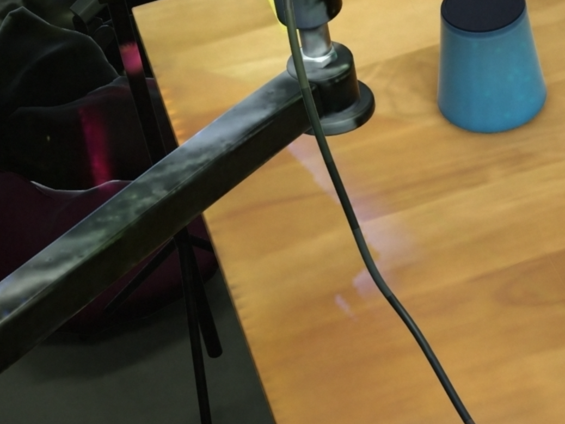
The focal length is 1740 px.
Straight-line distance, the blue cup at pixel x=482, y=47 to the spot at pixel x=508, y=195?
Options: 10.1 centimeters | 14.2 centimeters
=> 10.1 centimeters
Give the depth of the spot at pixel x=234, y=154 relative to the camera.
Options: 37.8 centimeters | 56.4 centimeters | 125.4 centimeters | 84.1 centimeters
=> 84.1 centimeters
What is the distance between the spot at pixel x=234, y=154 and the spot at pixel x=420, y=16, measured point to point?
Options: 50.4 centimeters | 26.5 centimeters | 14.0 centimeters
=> 50.4 centimeters
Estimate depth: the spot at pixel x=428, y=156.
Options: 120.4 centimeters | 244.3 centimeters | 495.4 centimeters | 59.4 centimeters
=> 120.4 centimeters
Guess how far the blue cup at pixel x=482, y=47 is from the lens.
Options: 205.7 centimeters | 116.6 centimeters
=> 116.6 centimeters
